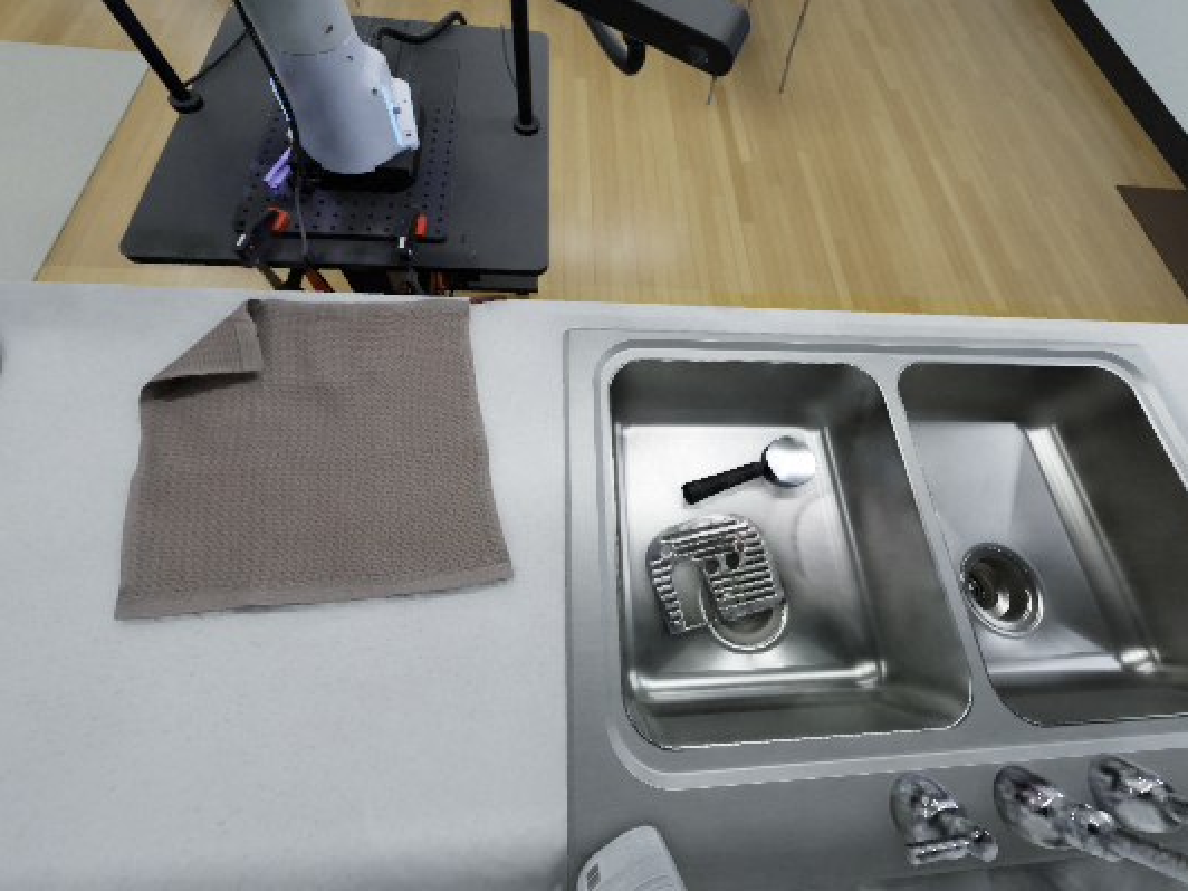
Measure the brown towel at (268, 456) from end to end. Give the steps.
Actual span ~ 34.5 cm
Edges: (138, 461), (488, 450)
Span in pixels = sqrt((488 - 138)**2 + (461 - 450)**2) = 350 px
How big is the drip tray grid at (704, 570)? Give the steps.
Actual span ~ 17.2 cm
Edges: (652, 585), (772, 552)
Span in pixels = sqrt((772 - 652)**2 + (585 - 552)**2) = 124 px
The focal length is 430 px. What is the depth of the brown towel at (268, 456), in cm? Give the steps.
Depth = focal length * actual span / span in pixels = 430 * 34.5 / 350 = 42.4 cm
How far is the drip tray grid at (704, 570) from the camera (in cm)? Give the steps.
Depth = focal length * actual span / span in pixels = 430 * 17.2 / 124 = 59.6 cm
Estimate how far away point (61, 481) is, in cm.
42.3
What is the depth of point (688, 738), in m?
0.416
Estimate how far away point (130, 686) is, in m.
0.370
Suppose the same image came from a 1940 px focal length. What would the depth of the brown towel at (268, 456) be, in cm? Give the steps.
Depth = focal length * actual span / span in pixels = 1940 * 34.5 / 350 = 191.2 cm
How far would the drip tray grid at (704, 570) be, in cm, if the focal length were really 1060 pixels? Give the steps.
Depth = focal length * actual span / span in pixels = 1060 * 17.2 / 124 = 147.0 cm
